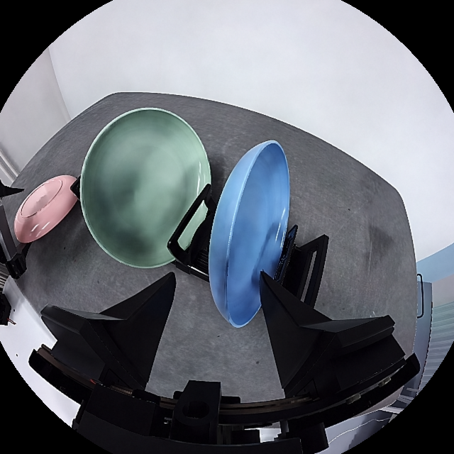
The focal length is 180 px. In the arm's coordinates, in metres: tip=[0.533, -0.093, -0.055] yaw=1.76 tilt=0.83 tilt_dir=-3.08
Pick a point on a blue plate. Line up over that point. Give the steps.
Blue plate: at (250, 207)
Going straight down, the gripper lands at: (214, 284)
Gap right in the picture ≈ 0.037 m
Gap up in the picture ≈ 0.080 m
Picture right, in the arm's axes = (cos(yaw), sin(yaw)) = (cos(1.76), sin(1.76)) = (-0.188, 0.982)
Picture up, in the arm's axes = (-sin(yaw), cos(yaw)) = (-0.982, -0.188)
Move = gap right × picture right + gap up × picture up = 0.037 × (-0.188, 0.982) + 0.080 × (-0.982, -0.188) = (-0.086, 0.021) m
Goal = tip + move = (0.533, -0.093) + (-0.086, 0.021) = (0.447, -0.072) m
Distance to move = √((-0.086)² + 0.021²) = 0.089 m
Already lined up (within 0.02 m)? 0.089 ≥ 0.02, so no
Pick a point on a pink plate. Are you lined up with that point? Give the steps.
Pink plate: at (30, 223)
Going straight down, the gripper lands at: (214, 284)
Gap right in the picture ≈ -0.331 m
Gap up in the picture ≈ 0.061 m
Picture right, in the arm's axes = (cos(yaw), sin(yaw)) = (cos(1.76), sin(1.76)) = (-0.188, 0.982)
Picture up, in the arm's axes = (-sin(yaw), cos(yaw)) = (-0.982, -0.188)
Move = gap right × picture right + gap up × picture up = -0.331 × (-0.188, 0.982) + 0.061 × (-0.982, -0.188) = (0.002, -0.337) m
Goal = tip + move = (0.533, -0.093) + (0.002, -0.337) = (0.535, -0.430) m
Distance to move = √(0.002² + (-0.337)²) = 0.337 m
Lined up (within 0.02 m)? 0.337 ≥ 0.02, so no
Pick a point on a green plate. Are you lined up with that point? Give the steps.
Green plate: at (129, 204)
Going straight down, the gripper lands at: (214, 284)
Gap right in the picture ≈ -0.102 m
Gap up in the picture ≈ 0.087 m
Picture right, in the arm's axes = (cos(yaw), sin(yaw)) = (cos(1.76), sin(1.76)) = (-0.188, 0.982)
Picture up, in the arm's axes = (-sin(yaw), cos(yaw)) = (-0.982, -0.188)
Move = gap right × picture right + gap up × picture up = -0.102 × (-0.188, 0.982) + 0.087 × (-0.982, -0.188) = (-0.066, -0.117) m
Goal = tip + move = (0.533, -0.093) + (-0.066, -0.117) = (0.467, -0.210) m
Distance to move = √((-0.066)² + (-0.117)²) = 0.134 m
Lined up (within 0.02 m)? 0.134 ≥ 0.02, so no
